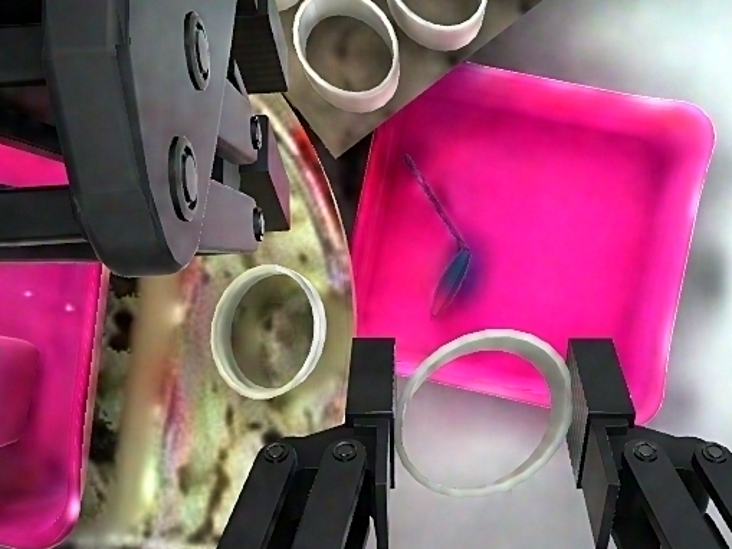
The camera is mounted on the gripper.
Prompt: dist the point at 445,322 to the ring at 542,360, in millimetres? Digits only.
Response: 121

Prompt: please estimate depth for the ring at 542,360
Use millimetres. Digits only.
Response: 156

Prompt: Can you tell how far the point at 399,338 is from the camera, in millimetres? Digits only.
Response: 278

